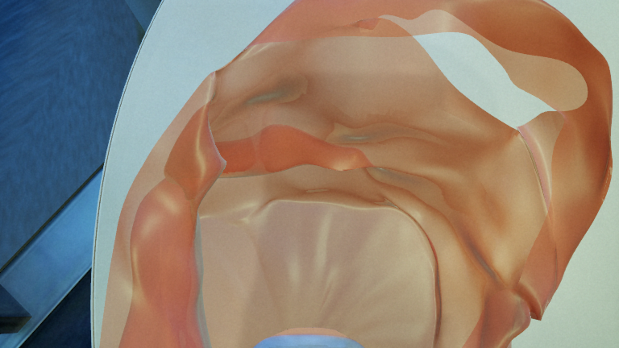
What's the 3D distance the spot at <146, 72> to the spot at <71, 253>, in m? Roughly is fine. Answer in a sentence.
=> As the crow flies, the spot at <146, 72> to the spot at <71, 253> is 1.26 m.
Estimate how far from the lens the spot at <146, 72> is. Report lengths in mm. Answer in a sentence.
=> Seen from the camera, the spot at <146, 72> lies at a depth of 290 mm.
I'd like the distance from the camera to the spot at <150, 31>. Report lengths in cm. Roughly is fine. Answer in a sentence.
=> The depth of the spot at <150, 31> is 30 cm.
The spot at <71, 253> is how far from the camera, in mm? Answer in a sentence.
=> The camera is separated from the spot at <71, 253> by 1327 mm.
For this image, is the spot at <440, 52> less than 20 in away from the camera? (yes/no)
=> Yes.
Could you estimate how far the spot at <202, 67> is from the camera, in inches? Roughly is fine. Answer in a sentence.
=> From the lens, the spot at <202, 67> is about 11 in away.
